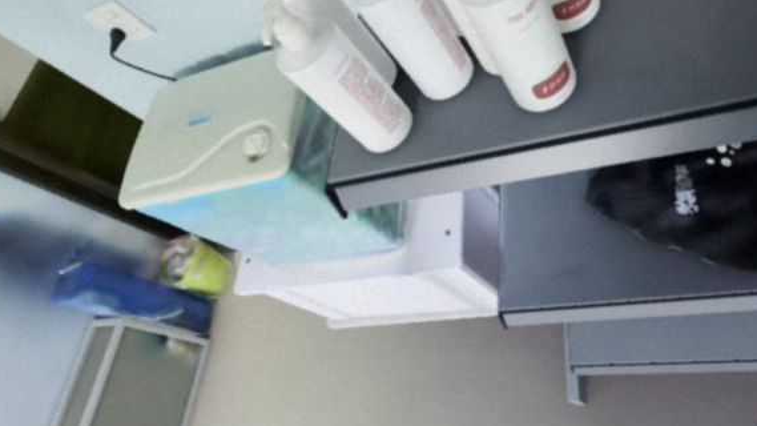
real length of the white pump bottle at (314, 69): 17.5 centimeters
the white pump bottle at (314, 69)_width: 5.7 centimeters
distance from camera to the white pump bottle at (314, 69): 41.0 centimeters
